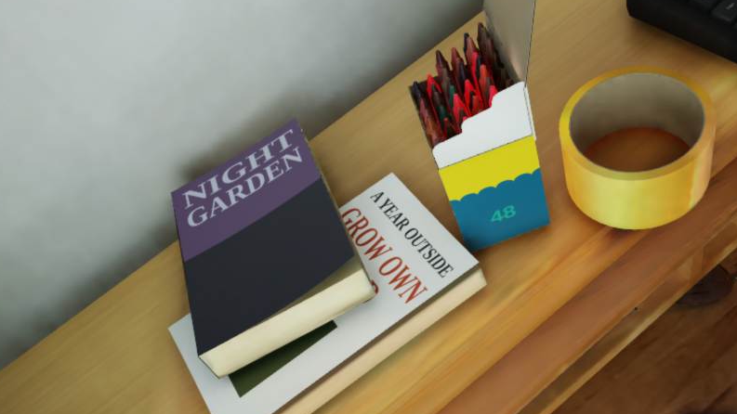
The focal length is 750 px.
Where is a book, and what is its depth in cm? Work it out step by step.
Position in the image: (286, 282)
Edges: (186, 285), (337, 206)
Apparent span = √((337 − 186)² + (285 − 206)²) = 170 px
Physical span ≈ 10.9 cm
Distance = focal length × physical span ÷ apparent span = 750 × 10.9 ÷ 170 = 48.1 cm
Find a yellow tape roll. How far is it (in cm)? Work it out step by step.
Position in the image: (630, 193)
Edges: (638, 65), (638, 229)
Apparent span = 229 − 65 = 164 px
Physical span ≈ 10.2 cm
Distance = focal length × physical span ÷ apparent span = 750 × 10.2 ÷ 164 = 46.6 cm
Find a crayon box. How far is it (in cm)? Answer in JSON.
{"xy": [501, 175], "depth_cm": 43.0}
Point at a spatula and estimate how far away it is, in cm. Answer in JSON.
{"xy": [718, 282], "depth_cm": 88.8}
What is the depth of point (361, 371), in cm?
44.9
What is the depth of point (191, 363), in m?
0.462
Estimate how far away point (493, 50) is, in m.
0.416
